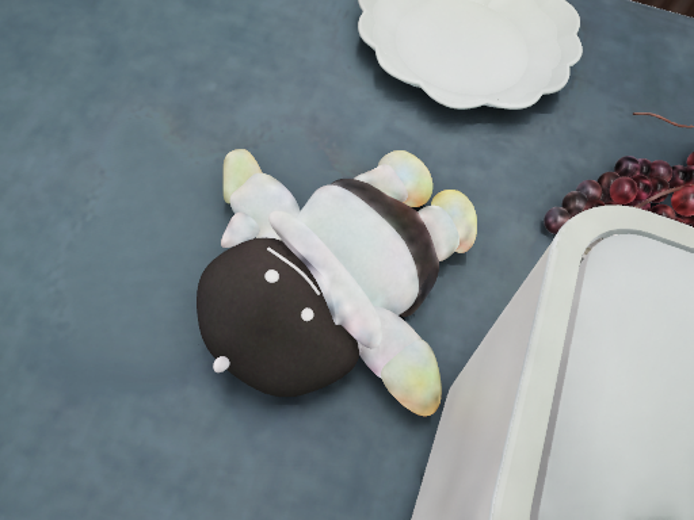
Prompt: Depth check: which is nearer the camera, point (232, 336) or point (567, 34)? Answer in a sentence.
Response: When point (232, 336) and point (567, 34) are compared by distance to the camera, the closer is point (232, 336).

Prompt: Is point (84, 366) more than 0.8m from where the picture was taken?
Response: No

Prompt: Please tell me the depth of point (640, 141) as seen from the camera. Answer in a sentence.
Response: In this image, the depth of point (640, 141) is roughly 0.445m.

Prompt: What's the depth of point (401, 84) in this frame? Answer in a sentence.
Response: The estimated depth of point (401, 84) from the camera is 0.448m.

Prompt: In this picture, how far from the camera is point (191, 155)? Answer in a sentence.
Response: Point (191, 155) is at a depth of 0.399m.

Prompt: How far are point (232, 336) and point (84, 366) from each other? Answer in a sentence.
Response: As the crow flies, point (232, 336) to point (84, 366) is 0.097m.

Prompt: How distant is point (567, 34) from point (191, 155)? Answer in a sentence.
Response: The actual distance between point (191, 155) and point (567, 34) is close to 0.290m.

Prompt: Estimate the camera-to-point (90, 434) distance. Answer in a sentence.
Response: In this image, the depth of point (90, 434) is roughly 0.310m.

